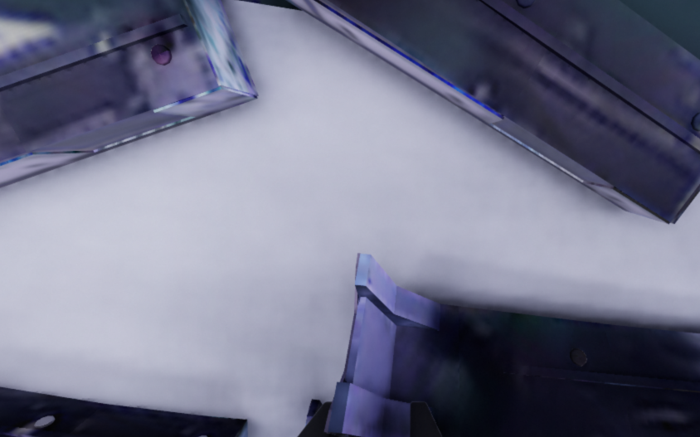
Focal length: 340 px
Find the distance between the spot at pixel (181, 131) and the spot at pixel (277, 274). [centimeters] 7 cm.
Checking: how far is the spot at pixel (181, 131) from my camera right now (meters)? 0.15 m.
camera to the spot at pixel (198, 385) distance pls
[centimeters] 17 cm.
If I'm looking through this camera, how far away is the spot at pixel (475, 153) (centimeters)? 12 cm.
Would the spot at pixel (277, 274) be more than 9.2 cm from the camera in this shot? Yes.
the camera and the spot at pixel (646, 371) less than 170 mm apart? Yes.
